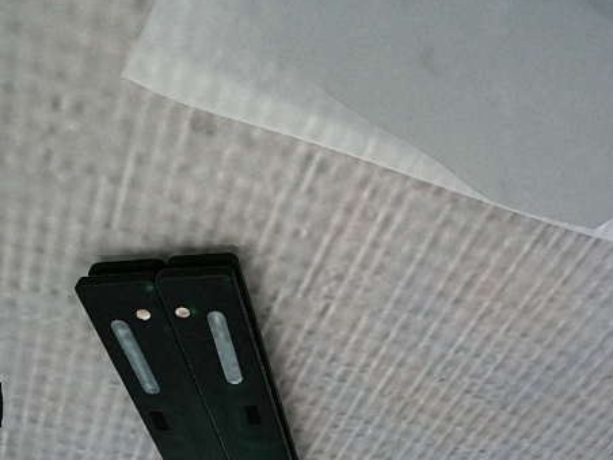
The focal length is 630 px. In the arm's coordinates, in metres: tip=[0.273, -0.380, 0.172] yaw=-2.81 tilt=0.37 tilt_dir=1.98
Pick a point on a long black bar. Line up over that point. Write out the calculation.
Long black bar: at (167, 371)
Where the gripper would land: (329, 34)
Error right in the picture ~ -0.070 m
Error up in the picture ~ -0.149 m
Picture right, in the arm's axes = (cos(yaw), sin(yaw)) = (cos(-2.81), sin(-2.81)) = (-0.946, -0.326)
Picture up, in the arm's axes = (-sin(yaw), cos(yaw)) = (0.326, -0.946)
Move = error right * picture right + error up * picture up = -0.070 * (-0.946, -0.326) + (-0.149) * (0.326, -0.946) = (0.018, 0.164) m
Goal = tip + move = (0.273, -0.380) + (0.018, 0.164) = (0.291, -0.216) m
Length of the move = sqrt(0.018**2 + 0.164**2) = 0.165 m
Already lined up (within 0.02 m)? 0.165 >= 0.02, so no
